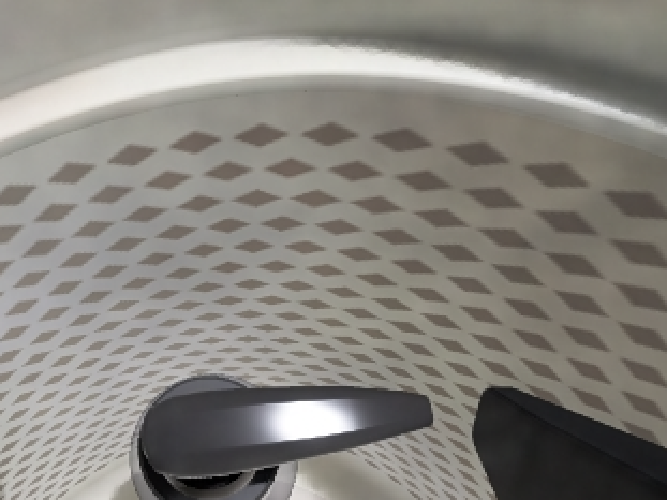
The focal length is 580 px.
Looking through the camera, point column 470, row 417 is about fourteen centimetres away.
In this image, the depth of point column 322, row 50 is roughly eight centimetres.
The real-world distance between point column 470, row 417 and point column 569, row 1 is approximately nine centimetres.
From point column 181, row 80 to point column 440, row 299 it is six centimetres.
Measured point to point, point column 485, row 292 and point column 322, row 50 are five centimetres apart.
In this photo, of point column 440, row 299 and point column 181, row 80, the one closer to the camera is point column 181, row 80.
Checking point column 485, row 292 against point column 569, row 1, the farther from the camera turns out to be point column 485, row 292.
